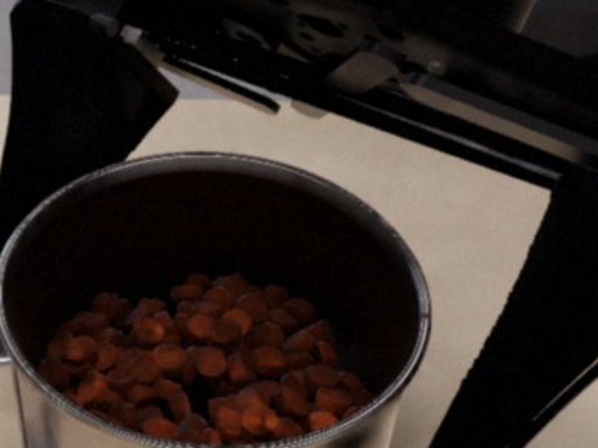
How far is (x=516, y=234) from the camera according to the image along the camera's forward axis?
1.051 ft

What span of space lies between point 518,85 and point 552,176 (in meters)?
0.02

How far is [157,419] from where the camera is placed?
0.608ft

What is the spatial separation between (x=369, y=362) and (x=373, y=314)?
1.3cm

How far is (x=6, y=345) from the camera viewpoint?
153mm

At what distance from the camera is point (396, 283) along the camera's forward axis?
0.613 feet

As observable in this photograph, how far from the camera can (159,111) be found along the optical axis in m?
0.23

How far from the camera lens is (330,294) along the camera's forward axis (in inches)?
8.40

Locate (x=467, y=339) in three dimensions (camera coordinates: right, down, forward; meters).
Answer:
(0.046, 0.033, 0.280)

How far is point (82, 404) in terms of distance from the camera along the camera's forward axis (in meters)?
0.19

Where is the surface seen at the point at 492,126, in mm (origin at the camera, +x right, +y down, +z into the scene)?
(32, -18, 165)

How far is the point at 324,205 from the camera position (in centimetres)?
20.1

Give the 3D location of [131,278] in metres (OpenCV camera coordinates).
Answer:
(-0.042, 0.014, 0.219)

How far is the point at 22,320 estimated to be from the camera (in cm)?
18.1
